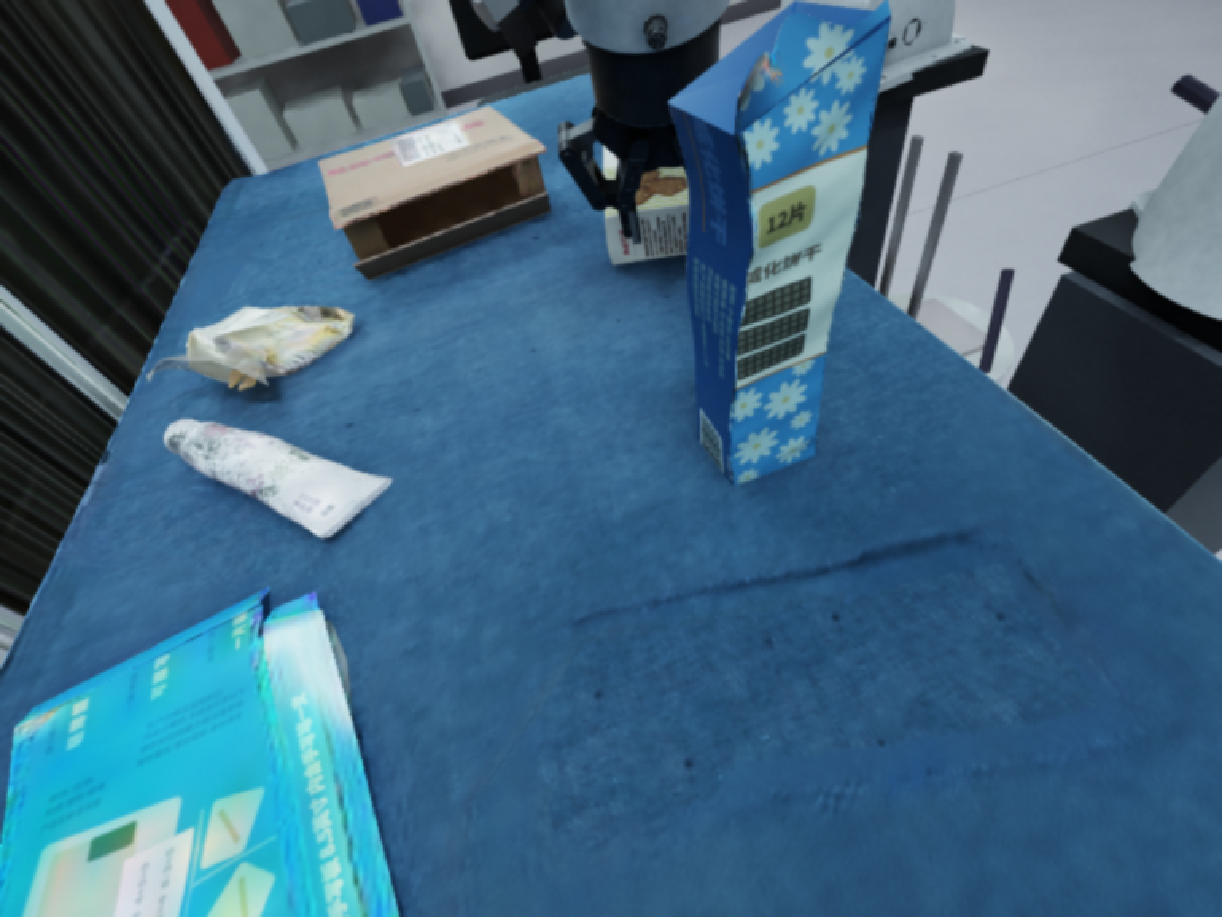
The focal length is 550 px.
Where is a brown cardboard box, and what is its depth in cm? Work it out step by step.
Pixel: (392, 204)
Opposite edges: (332, 224), (537, 157)
Apparent size = sqrt((537 - 332)**2 + (224 - 157)**2) = 216 px
Real size ~ 20.4 cm
Depth = focal length * real size / apparent size = 550 * 20.4 / 216 = 51.9 cm
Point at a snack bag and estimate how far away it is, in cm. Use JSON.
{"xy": [226, 344], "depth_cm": 42.8}
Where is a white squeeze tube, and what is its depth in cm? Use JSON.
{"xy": [304, 495], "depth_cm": 35.1}
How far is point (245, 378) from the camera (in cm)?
45.3
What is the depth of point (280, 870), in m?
0.222
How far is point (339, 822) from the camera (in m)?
0.231
